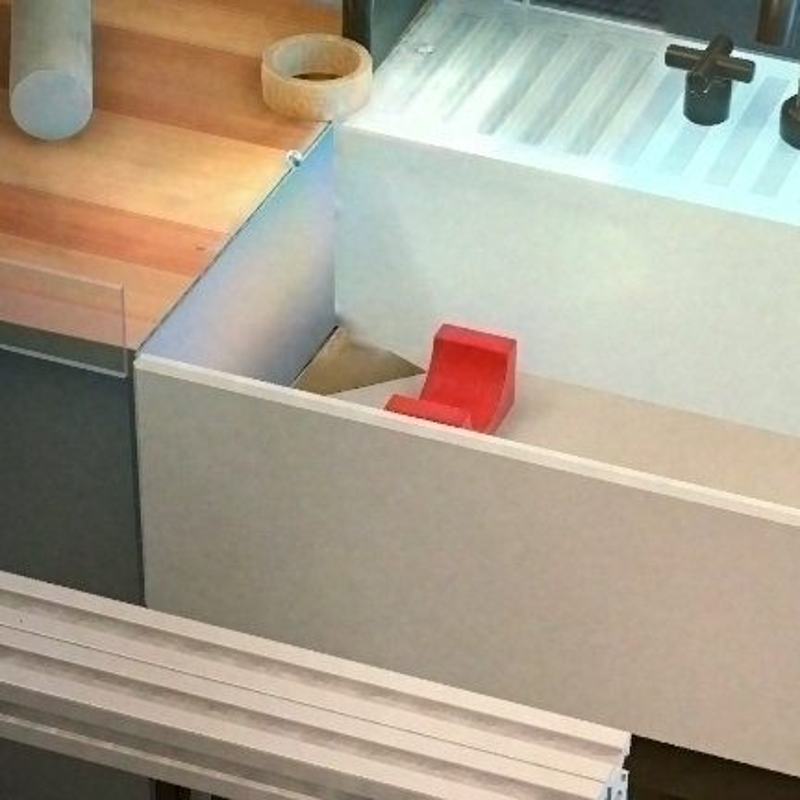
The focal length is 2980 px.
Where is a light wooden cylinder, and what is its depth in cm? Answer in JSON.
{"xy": [54, 76], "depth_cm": 106.7}
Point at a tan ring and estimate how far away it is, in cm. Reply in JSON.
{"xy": [289, 60], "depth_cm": 112.7}
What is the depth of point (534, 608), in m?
0.980
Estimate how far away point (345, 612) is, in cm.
100.6
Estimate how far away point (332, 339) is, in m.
1.152
